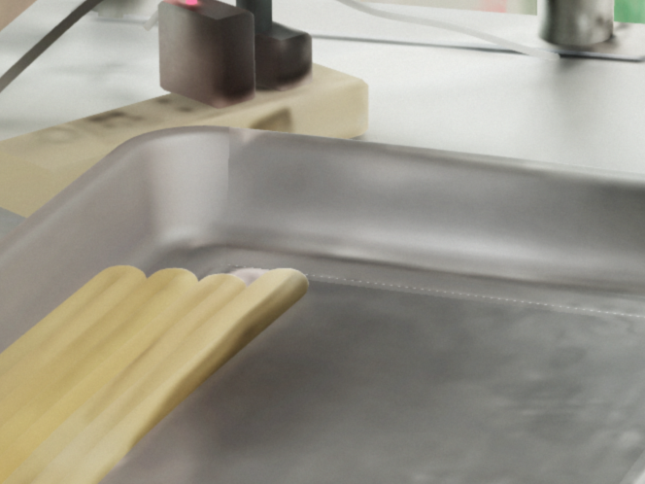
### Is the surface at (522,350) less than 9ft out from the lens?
Yes

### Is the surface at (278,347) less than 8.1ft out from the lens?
Yes

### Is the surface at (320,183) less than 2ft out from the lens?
No

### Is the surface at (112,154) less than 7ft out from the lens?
Yes

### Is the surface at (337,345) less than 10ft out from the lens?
Yes

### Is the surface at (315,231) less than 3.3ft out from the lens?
No

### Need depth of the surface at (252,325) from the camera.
5.4ft

